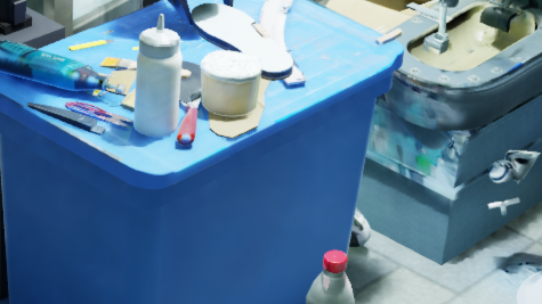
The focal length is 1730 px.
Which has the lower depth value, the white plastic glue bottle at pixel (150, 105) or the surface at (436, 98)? white plastic glue bottle at pixel (150, 105)
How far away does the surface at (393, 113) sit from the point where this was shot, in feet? 10.6
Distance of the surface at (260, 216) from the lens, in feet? 9.3
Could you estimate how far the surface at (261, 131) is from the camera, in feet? 8.8
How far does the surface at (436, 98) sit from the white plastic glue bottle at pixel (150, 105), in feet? 2.3
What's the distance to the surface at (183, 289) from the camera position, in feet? 9.1
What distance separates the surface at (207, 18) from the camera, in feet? 9.5
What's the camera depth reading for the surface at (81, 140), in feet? 8.5
